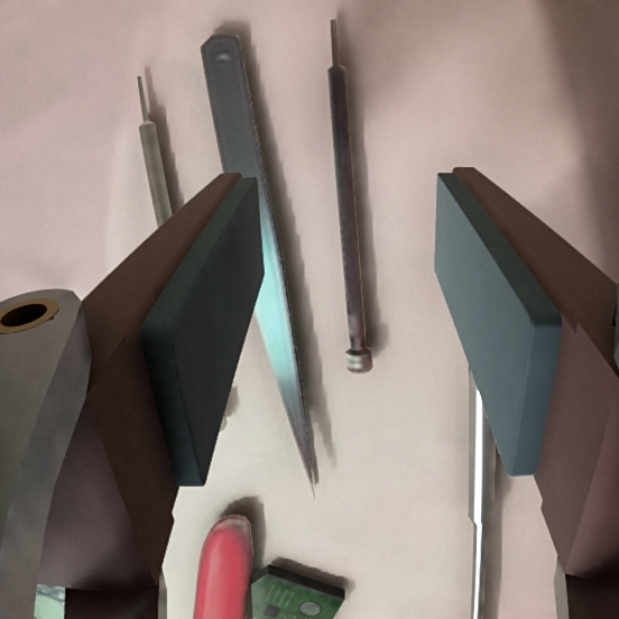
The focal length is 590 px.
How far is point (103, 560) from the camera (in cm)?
4.6
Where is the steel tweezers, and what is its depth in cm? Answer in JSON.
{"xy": [229, 98], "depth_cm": 12.2}
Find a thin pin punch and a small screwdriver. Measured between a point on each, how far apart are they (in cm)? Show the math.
Thin pin punch: at (153, 154), depth ≈ 12.4 cm
Small screwdriver: at (342, 141), depth ≈ 12.5 cm
Difference in the image plane ≈ 4.3 cm
Depth difference = 12.5 - 12.4 = 0.1 cm
Straight-line distance = sqrt(difference in the image plane^2 + depth difference^2) = sqrt(4.3^2 + 0.1^2) = 4.3 cm
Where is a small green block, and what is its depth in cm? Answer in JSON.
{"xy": [288, 616], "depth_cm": 16.6}
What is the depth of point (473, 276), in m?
0.076
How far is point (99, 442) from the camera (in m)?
0.041
